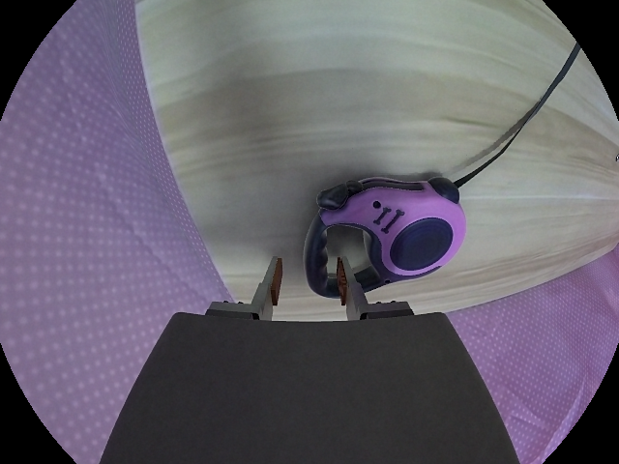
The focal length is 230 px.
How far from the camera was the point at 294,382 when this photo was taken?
0.06 meters

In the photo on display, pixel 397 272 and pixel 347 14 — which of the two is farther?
pixel 397 272

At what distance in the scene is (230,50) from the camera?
9.1 centimetres

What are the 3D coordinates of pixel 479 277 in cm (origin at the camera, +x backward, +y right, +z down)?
(-21.6, 20.5, 5.5)

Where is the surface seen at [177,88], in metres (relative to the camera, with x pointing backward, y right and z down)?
(-0.102, -0.080, -0.087)

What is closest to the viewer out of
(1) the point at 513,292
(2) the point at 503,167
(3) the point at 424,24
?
(3) the point at 424,24

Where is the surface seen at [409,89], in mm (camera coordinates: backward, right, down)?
(-105, 58, -83)

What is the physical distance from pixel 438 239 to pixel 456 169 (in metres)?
0.05

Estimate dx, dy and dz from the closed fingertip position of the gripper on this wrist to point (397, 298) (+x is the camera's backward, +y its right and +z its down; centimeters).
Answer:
(-5.9, 9.7, 4.8)

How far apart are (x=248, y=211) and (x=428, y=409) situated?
0.510 ft

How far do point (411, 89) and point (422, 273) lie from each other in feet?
0.43

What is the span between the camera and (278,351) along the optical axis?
2.94 inches

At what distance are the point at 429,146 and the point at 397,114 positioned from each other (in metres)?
0.03

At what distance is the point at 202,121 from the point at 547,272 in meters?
0.50

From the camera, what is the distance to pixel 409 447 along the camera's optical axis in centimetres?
3.8

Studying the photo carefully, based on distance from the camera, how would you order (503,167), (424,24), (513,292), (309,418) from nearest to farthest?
(309,418) → (424,24) → (503,167) → (513,292)

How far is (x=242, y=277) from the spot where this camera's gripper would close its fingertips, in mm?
76

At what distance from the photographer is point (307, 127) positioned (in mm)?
123

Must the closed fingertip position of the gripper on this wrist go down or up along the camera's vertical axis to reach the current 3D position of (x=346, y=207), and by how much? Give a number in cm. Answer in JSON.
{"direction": "up", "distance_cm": 4.0}

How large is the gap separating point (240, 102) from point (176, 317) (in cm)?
11.8

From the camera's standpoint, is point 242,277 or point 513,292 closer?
point 242,277

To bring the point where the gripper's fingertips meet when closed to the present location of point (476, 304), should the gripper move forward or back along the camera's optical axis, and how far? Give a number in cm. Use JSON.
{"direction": "forward", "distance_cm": 8.4}

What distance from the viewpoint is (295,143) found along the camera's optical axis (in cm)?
12.9

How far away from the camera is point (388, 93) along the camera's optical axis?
108 mm

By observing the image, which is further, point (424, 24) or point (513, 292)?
point (513, 292)

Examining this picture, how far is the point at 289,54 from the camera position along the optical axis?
0.10m

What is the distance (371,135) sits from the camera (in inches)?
4.92
